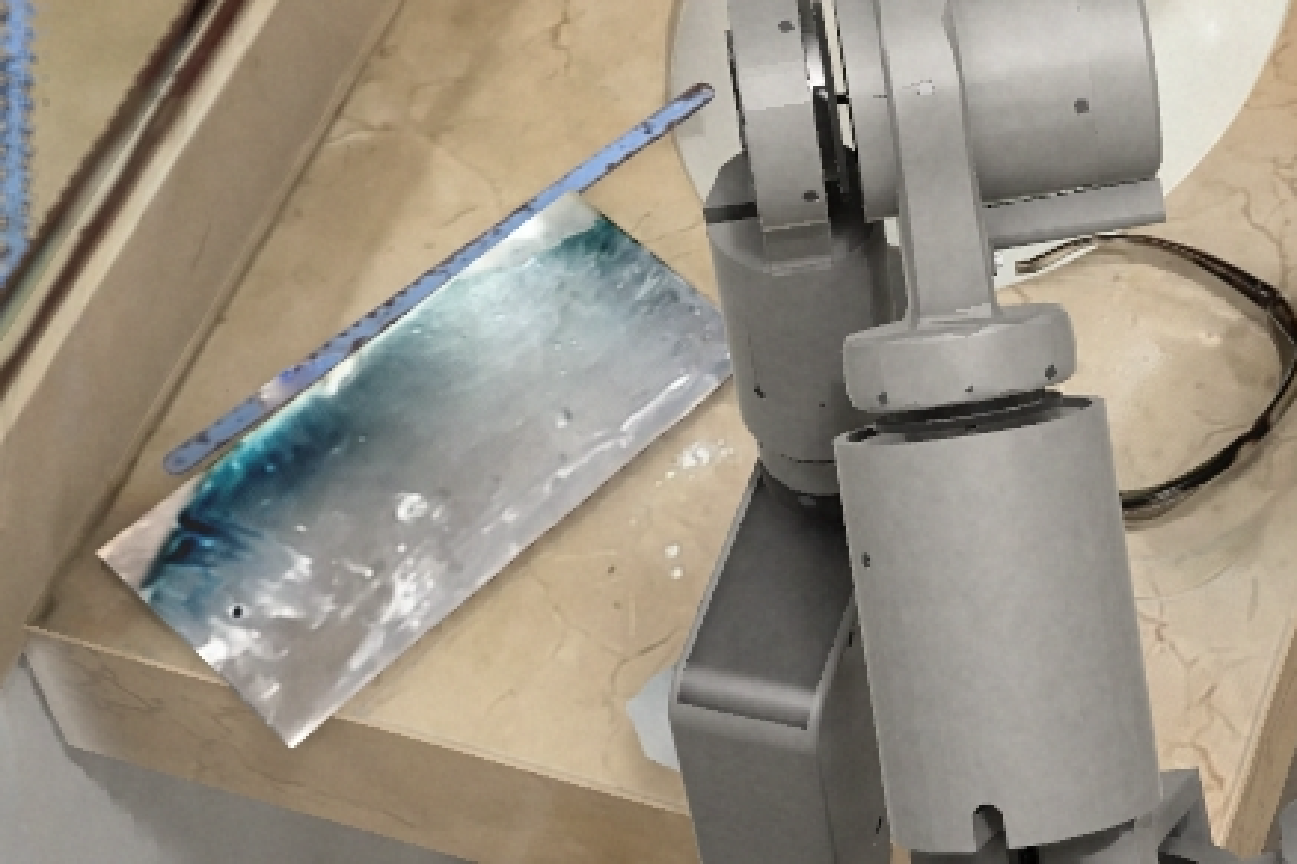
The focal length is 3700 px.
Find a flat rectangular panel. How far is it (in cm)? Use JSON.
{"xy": [292, 562], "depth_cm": 155.2}
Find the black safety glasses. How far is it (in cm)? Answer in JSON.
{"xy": [1256, 289], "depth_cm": 160.5}
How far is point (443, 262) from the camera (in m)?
1.666
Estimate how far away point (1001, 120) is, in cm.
94.5
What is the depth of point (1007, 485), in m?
0.939
